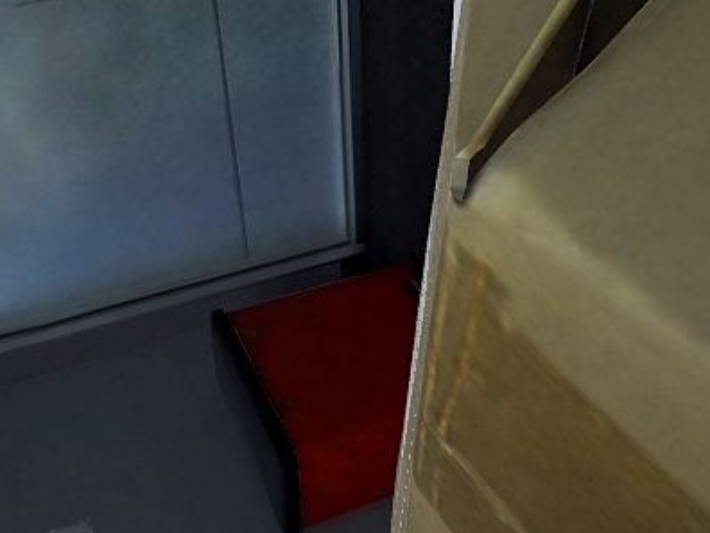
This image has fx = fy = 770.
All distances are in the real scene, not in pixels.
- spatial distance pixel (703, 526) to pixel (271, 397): 1913 millimetres
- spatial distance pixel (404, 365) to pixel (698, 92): 2007 millimetres
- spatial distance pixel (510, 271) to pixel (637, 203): 14 millimetres
